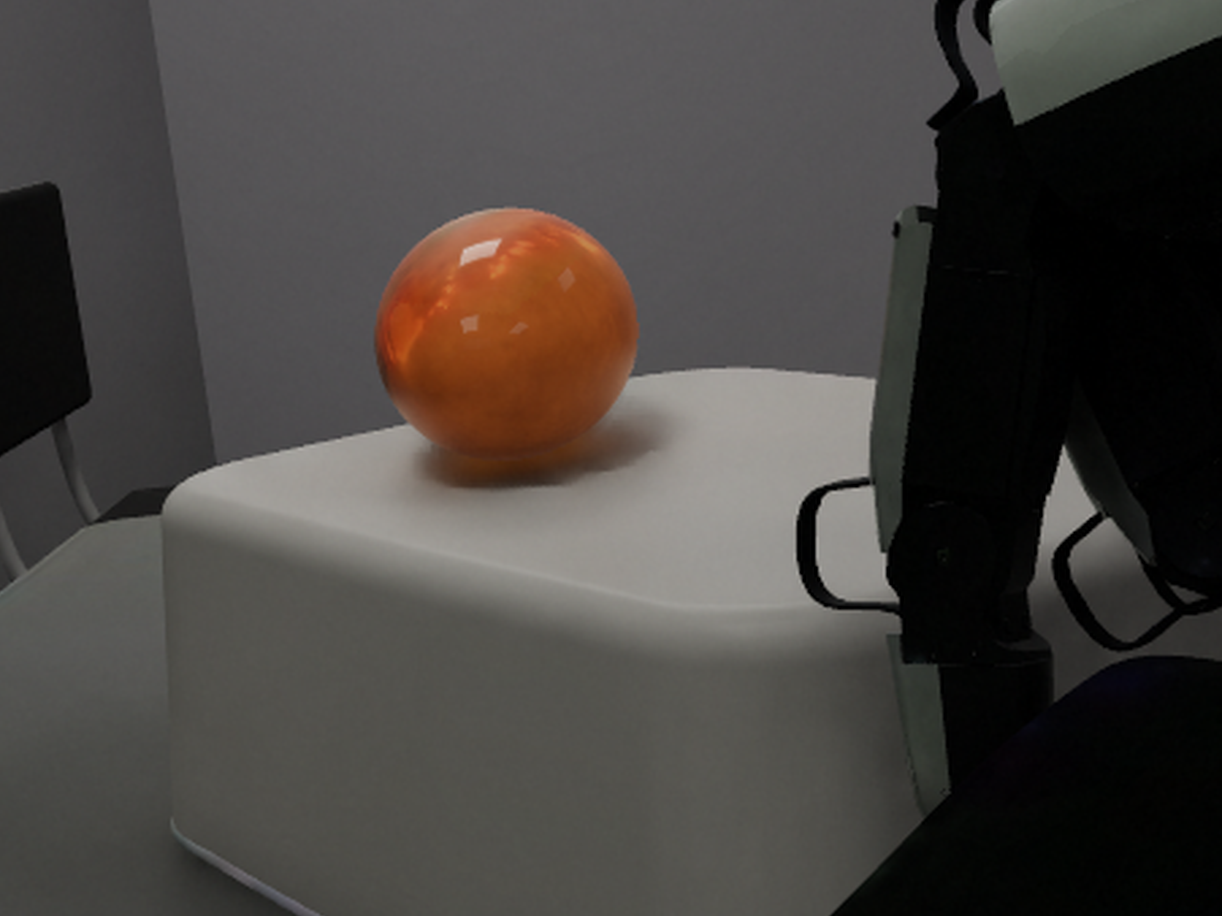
1. The orange mango at pixel <524, 356> less wide than 1 inch? Return a boolean.
False
